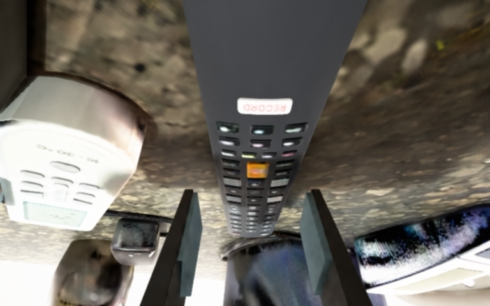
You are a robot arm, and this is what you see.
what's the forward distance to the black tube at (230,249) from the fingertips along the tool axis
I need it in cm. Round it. 9 centimeters.
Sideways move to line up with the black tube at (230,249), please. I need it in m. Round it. 0.02 meters left.
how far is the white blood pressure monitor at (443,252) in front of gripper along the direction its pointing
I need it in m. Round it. 0.02 meters.
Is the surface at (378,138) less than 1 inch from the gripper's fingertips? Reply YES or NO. NO.
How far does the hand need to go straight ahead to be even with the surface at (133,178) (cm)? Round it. 2 centimeters.
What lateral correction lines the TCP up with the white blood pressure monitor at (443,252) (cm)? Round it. 15 centimeters right.
